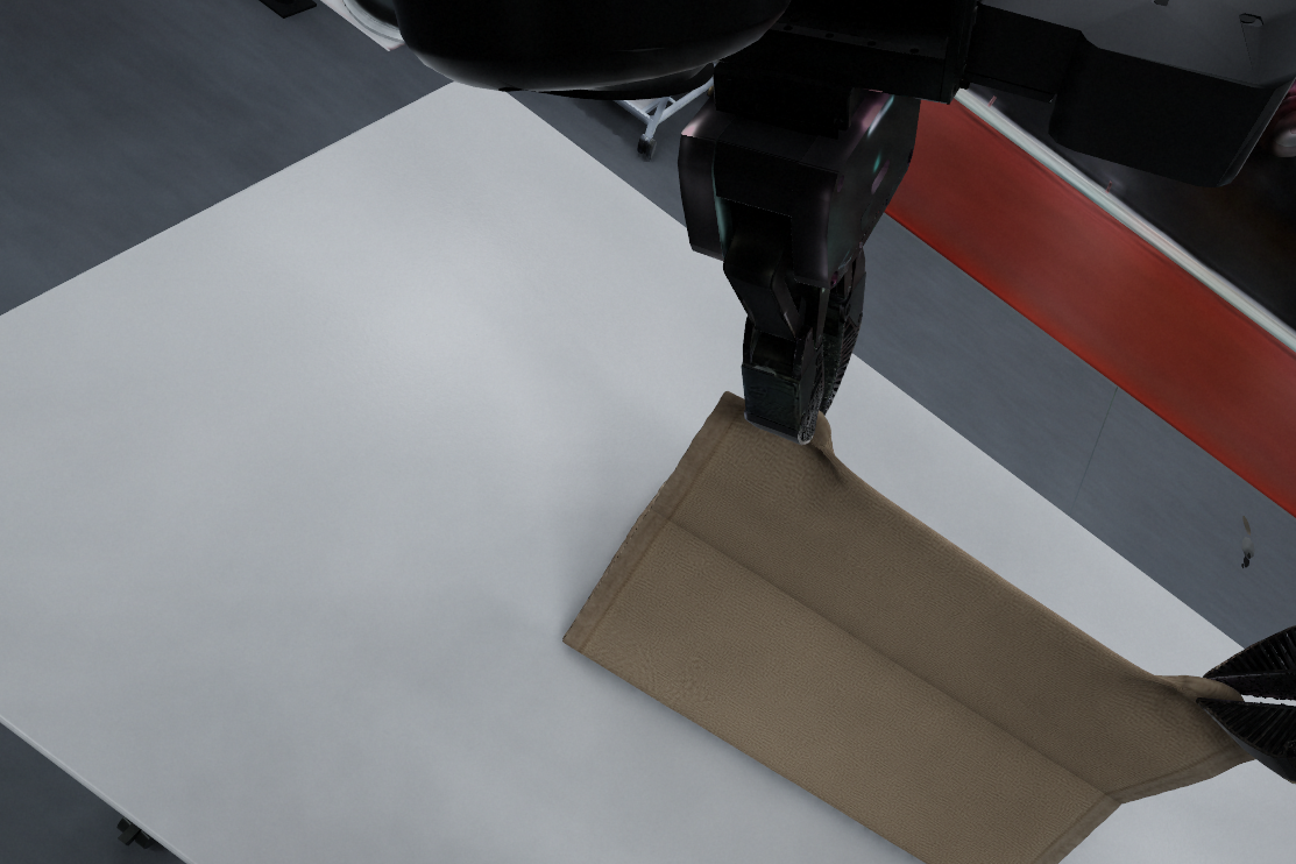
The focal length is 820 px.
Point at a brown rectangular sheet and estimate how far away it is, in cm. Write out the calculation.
Location: (933, 706)
Edges: (651, 501), (1130, 801)
Span in pixels = √((1130 − 651)² + (801 − 501)²) = 565 px
Real span ≈ 33.8 cm
Depth = focal length × real span ÷ span in pixels = 820 × 33.8 ÷ 565 = 49.1 cm
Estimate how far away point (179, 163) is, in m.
1.551
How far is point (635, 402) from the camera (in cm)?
63.3
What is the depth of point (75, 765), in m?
0.403
